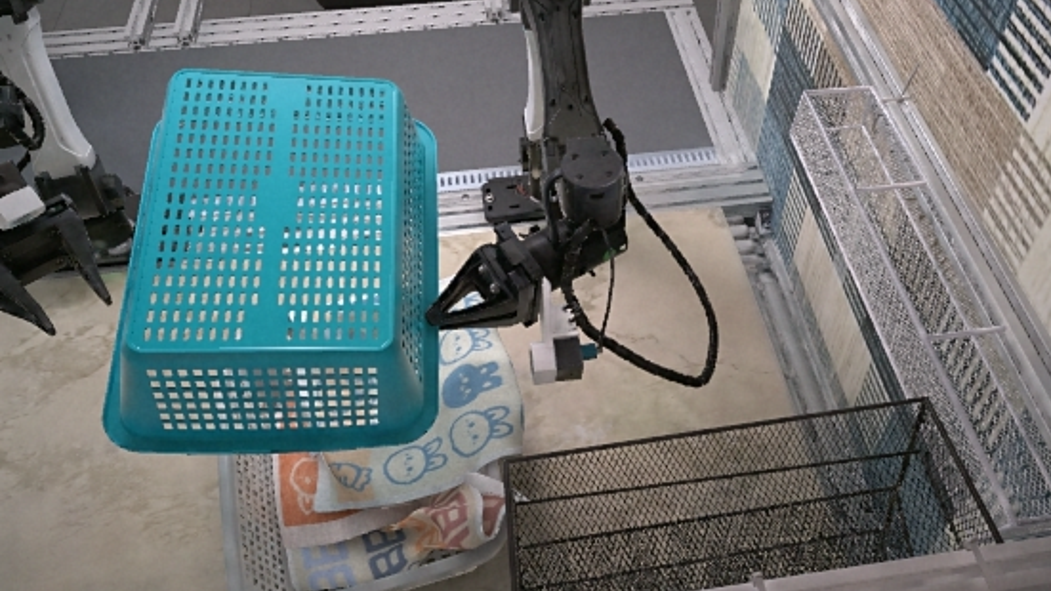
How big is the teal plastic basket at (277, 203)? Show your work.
Real size ≈ 32.8 cm
Edges: (268, 453), (283, 74)
Size in the image = √((283 − 268)² + (453 − 74)²) = 379 px
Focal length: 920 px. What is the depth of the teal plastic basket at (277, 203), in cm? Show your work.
Depth = focal length × real size / size in the image = 920 × 32.8 / 379 = 79.6 cm
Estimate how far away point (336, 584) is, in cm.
94.1
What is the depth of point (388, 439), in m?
0.772
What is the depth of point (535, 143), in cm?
118.6
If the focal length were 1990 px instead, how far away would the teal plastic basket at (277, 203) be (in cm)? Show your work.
Depth = focal length × real size / size in the image = 1990 × 32.8 / 379 = 172.2 cm
